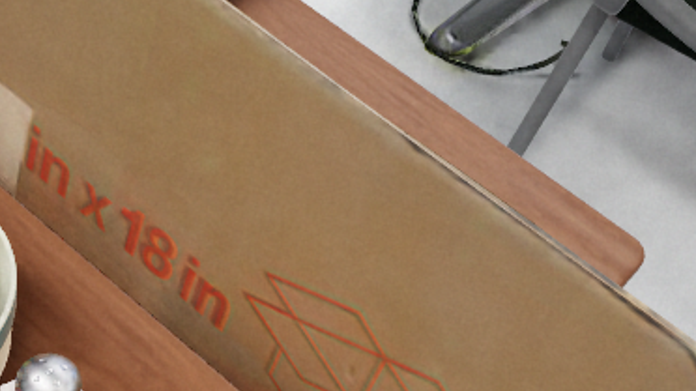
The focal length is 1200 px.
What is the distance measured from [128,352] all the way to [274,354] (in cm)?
7.7

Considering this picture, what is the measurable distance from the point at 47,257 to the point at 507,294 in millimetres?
258

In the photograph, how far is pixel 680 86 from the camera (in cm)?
204.5

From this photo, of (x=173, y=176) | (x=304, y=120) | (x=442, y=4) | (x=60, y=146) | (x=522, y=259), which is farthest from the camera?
(x=442, y=4)

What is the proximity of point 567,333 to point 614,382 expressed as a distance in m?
0.028

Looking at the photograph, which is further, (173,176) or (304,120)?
(173,176)

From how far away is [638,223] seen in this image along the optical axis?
1.821 m

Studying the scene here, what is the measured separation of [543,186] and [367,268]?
394 mm

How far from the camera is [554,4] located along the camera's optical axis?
2.114 metres

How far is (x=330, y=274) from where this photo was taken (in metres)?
0.586

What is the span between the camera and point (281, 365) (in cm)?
63.4

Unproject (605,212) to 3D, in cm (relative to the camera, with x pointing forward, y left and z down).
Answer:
(182.1, -38.3, 2.6)

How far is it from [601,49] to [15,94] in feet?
5.022

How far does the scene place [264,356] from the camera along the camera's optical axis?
0.639 m

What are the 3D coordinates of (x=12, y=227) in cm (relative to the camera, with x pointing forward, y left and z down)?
(64.9, 18.4, 1.7)

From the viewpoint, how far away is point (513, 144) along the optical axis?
1.606m

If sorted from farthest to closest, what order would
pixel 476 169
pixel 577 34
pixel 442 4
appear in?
pixel 442 4 → pixel 577 34 → pixel 476 169

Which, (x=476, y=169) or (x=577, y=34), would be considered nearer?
(x=476, y=169)

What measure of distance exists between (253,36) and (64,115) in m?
0.153

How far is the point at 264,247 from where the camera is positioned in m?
0.606

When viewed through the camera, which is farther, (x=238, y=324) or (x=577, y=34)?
(x=577, y=34)

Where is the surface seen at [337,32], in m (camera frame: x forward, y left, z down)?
(0.998, 0.009, -0.134)

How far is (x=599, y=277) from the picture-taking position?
19.68 inches
